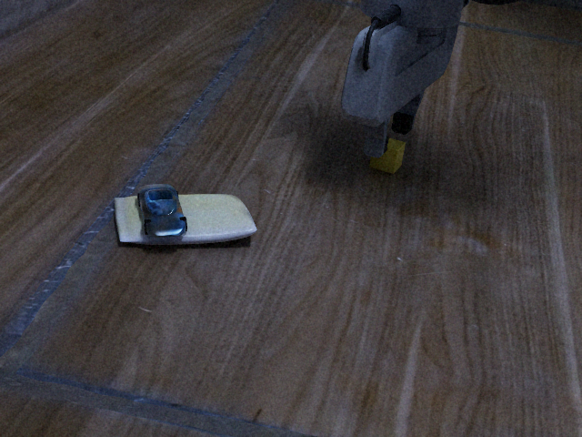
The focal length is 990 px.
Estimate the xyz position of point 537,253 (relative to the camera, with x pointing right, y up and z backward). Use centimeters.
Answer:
(20.3, -2.9, -82.0)

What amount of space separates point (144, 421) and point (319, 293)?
0.194 metres

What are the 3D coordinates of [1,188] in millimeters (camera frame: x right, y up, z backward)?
(-234, 25, -803)

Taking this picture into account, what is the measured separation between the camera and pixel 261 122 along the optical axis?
3.311 ft

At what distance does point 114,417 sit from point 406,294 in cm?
25.6

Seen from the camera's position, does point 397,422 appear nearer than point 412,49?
Yes

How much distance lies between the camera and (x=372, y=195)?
0.882 m

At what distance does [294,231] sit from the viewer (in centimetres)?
79.9

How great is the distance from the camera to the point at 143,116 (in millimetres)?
982

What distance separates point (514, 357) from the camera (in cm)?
67.3

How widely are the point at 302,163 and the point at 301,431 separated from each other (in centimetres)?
39.5

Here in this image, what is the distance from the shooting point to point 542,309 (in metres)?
0.736

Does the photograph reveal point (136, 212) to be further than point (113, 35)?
No

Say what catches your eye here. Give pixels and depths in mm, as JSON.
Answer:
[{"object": "toy car", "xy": [165, 212], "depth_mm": 747}]

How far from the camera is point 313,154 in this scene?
95.1 cm

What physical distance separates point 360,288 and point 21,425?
0.914ft

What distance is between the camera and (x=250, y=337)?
0.654 m

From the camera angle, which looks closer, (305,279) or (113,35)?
(305,279)
